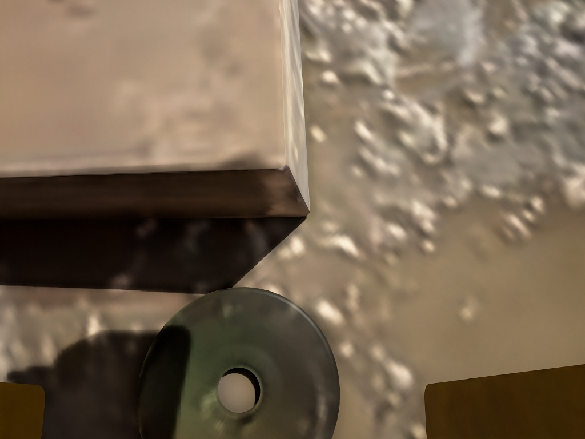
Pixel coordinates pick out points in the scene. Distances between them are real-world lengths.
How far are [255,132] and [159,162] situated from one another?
0.027 m

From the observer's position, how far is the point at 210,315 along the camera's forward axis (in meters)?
0.128

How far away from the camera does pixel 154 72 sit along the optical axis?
0.322ft

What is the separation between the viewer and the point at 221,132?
93mm

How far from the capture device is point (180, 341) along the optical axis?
0.126m

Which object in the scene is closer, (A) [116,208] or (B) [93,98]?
(B) [93,98]

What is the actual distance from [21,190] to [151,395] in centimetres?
8.1

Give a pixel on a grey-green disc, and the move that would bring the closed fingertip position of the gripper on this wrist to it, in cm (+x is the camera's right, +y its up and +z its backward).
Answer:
(190, 400), offset (-2.2, -1.9, -4.1)

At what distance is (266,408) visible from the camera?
11.9 cm

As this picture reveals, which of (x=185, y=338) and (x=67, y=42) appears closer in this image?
(x=67, y=42)

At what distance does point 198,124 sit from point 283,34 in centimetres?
3.8

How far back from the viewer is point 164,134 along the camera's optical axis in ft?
0.308

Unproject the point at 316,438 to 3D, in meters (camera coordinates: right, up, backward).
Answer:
(0.008, -0.077, -0.118)

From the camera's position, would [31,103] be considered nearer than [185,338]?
Yes

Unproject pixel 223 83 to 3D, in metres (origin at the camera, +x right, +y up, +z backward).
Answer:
(-0.020, 0.039, -0.096)

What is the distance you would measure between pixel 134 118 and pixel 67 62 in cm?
3.0

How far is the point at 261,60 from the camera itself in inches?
3.80

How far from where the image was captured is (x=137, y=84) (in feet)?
0.321
